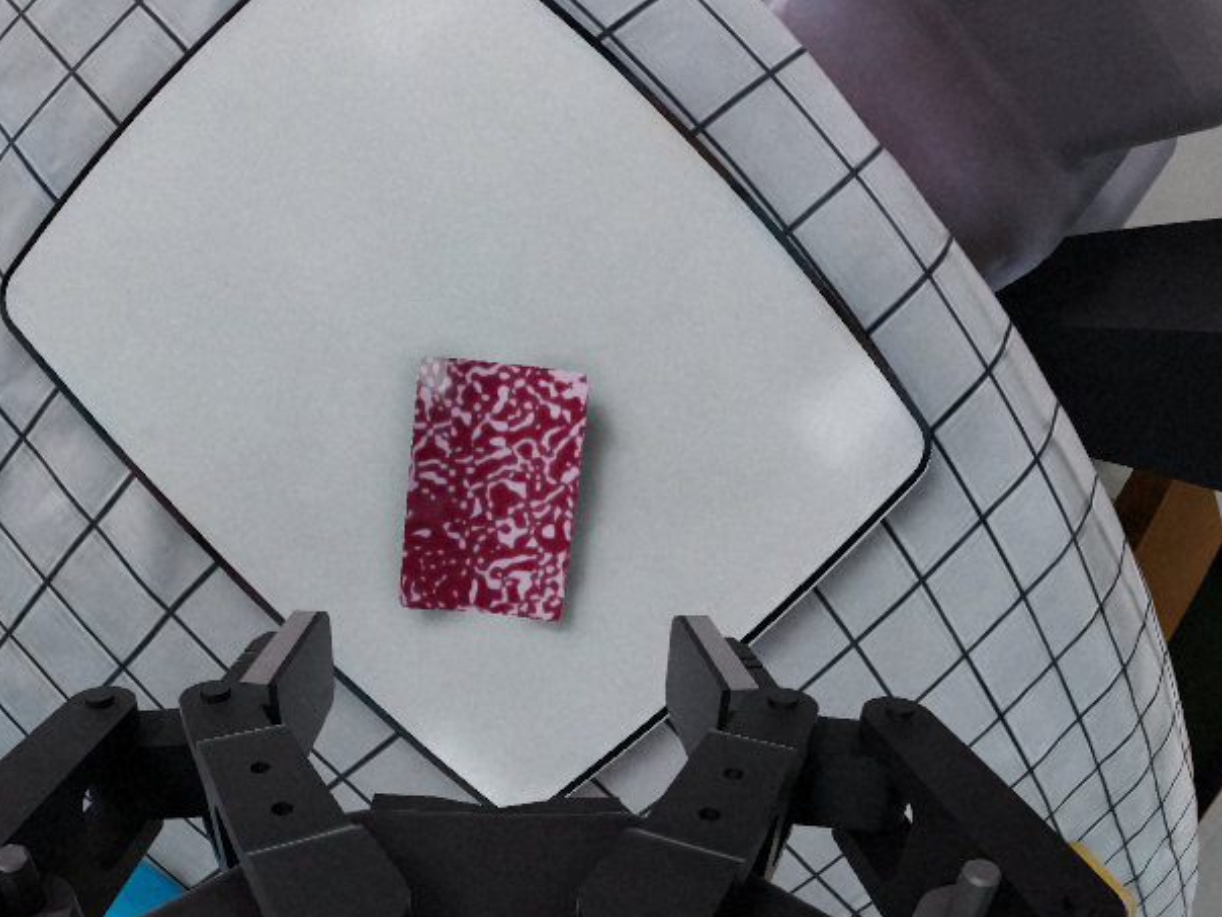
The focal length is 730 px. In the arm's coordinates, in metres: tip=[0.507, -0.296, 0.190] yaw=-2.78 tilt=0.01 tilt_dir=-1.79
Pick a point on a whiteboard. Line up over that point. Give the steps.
Whiteboard: at (389, 118)
Going straight down, the gripper lands at: (500, 535)
Gap right in the image ≈ -0.039 m
Gap up in the image ≈ 0.142 m
Image right, in the arm's axes = (cos(yaw), sin(yaw)) = (cos(-2.78), sin(-2.78)) = (-0.935, -0.354)
Image up, in the arm's axes = (-sin(yaw), cos(yaw)) = (0.354, -0.935)
Move = gap right · image right + gap up · image up = -0.039 · (-0.935, -0.354) + 0.142 · (0.354, -0.935) = (0.087, -0.119) m
Goal = tip + move = (0.507, -0.296) + (0.087, -0.119) = (0.594, -0.415) m
Distance to move = √(0.087² + (-0.119)²) = 0.147 m
Already lined up (within 0.02 m)? 0.147 ≥ 0.02, so no
